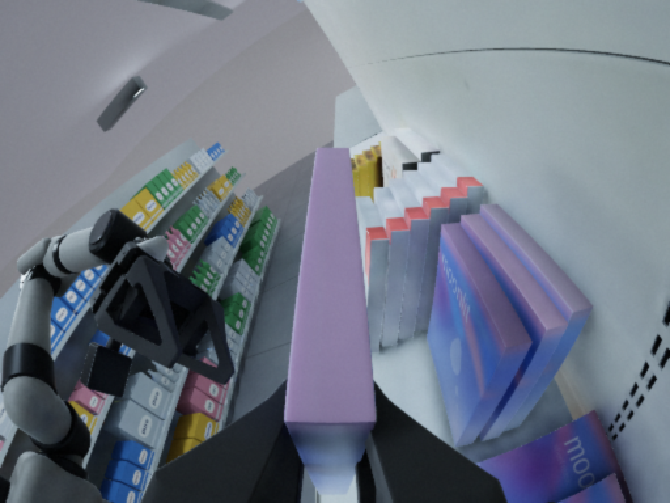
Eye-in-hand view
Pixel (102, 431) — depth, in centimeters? 122.0 cm
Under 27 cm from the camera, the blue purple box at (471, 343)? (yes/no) yes
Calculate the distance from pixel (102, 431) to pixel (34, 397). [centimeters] 161.5 cm
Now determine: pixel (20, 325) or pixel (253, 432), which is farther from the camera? pixel (20, 325)
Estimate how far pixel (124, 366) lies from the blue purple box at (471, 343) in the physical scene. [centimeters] 29.7 cm
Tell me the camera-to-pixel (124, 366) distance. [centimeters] 23.1 cm
